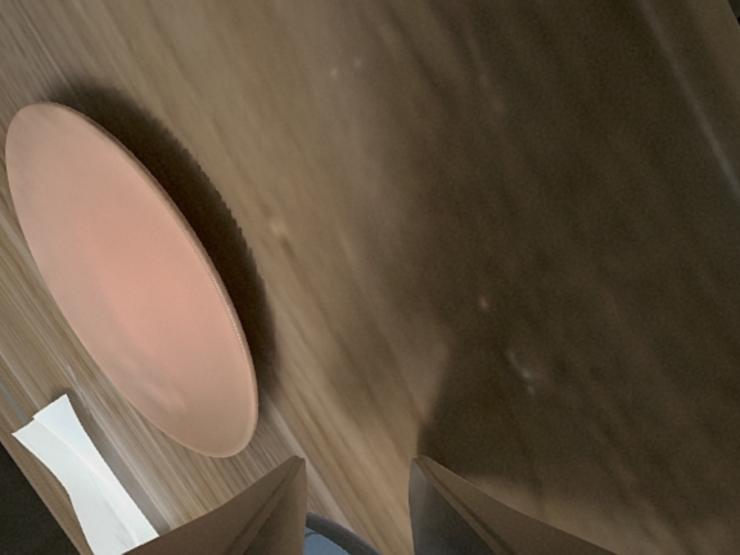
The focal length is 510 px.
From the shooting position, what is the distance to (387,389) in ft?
0.326

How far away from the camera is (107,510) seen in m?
0.331

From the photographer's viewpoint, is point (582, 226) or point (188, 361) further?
point (188, 361)

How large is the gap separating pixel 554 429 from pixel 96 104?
0.382ft

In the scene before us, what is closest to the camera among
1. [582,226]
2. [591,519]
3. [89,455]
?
[582,226]

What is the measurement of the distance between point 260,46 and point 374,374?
6.1 cm

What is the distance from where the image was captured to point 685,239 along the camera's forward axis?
0.056 metres

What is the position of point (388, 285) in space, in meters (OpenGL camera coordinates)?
(0.003, -0.001, -0.086)

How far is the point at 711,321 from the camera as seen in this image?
59 millimetres

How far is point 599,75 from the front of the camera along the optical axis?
0.177 ft

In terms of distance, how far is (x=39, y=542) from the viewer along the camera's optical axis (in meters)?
0.583

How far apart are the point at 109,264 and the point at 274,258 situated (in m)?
0.067

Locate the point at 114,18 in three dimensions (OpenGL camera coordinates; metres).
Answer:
(-0.050, 0.050, -0.097)

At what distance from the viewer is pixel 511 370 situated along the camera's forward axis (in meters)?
0.079

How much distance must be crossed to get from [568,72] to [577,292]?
0.088 ft

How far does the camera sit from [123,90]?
0.106 m

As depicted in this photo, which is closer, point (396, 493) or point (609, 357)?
point (609, 357)
